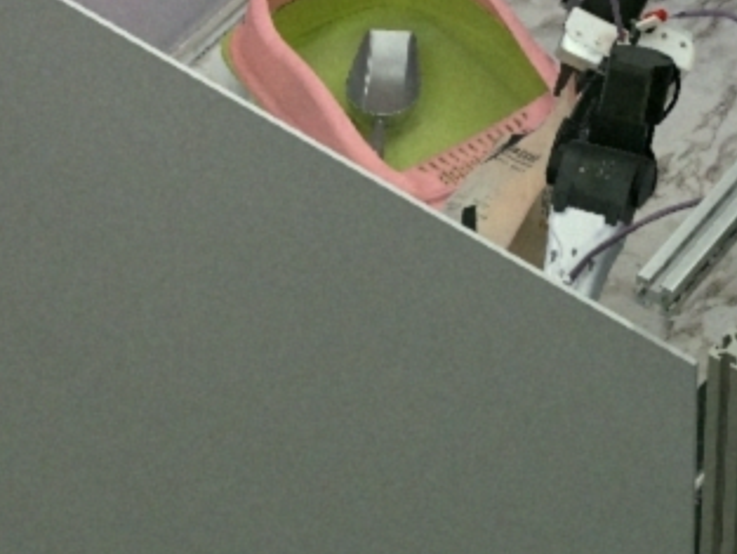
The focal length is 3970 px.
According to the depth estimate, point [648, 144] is 3.53 m from the camera.
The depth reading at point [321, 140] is 4.13 m.
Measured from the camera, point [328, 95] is 4.12 m away.
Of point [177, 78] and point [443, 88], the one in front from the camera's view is point [177, 78].
